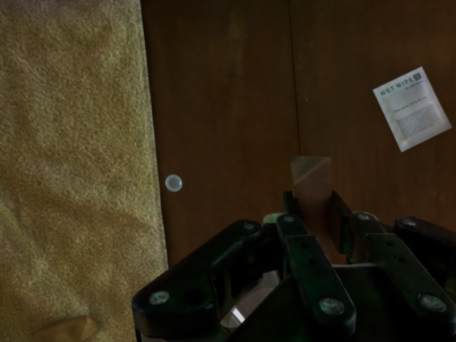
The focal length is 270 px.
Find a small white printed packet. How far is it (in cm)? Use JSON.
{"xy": [412, 106], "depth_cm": 31.3}
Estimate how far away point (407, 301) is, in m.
0.069
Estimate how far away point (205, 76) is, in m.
0.309
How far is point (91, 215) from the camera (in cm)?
30.4
